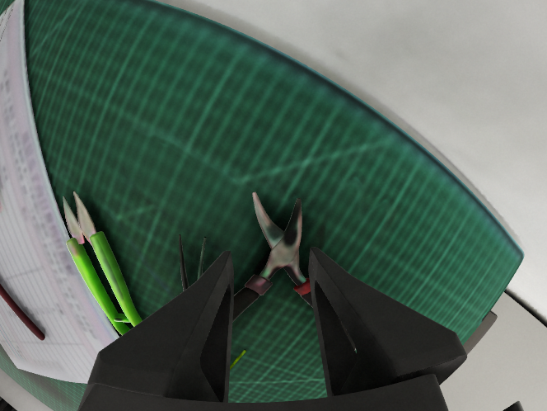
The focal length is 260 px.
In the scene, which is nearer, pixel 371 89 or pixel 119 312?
pixel 371 89

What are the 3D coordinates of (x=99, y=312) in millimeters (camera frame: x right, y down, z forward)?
(-110, 68, 132)

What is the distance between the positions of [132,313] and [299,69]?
0.507ft

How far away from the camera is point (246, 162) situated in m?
0.12

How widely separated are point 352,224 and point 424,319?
3.02 inches

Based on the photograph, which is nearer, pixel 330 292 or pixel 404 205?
pixel 330 292

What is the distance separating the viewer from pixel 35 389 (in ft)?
0.57

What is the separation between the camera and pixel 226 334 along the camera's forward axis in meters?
0.09

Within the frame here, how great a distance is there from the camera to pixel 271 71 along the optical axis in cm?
10.6

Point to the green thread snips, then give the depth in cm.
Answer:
(100, 247), 11.6 cm

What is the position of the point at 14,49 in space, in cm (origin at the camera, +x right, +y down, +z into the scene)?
(-16.3, -10.0, 8.7)

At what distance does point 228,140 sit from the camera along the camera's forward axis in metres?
0.11

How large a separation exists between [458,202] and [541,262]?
0.12 m

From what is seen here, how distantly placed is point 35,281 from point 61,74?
14.1 cm

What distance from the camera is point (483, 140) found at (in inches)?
2.98

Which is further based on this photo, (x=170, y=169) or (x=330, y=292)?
(x=170, y=169)

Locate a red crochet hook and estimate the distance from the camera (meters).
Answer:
(4,295), 0.125 meters

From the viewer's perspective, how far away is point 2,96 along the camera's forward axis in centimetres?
9.5

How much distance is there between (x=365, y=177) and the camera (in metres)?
0.12
